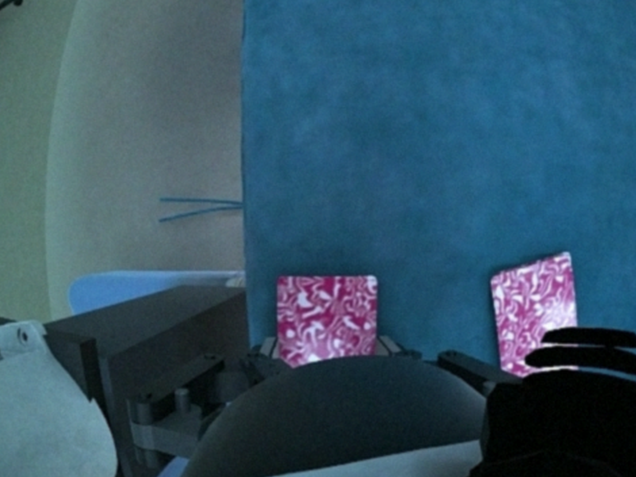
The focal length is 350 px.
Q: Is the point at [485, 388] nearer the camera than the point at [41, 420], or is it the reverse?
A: The point at [485, 388]
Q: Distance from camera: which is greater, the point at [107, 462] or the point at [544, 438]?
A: The point at [107, 462]
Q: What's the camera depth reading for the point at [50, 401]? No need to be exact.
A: 18cm
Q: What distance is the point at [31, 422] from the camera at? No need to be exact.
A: 15cm
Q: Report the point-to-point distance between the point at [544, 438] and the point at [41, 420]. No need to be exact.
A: 27cm
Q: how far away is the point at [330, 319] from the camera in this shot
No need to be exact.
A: 18cm
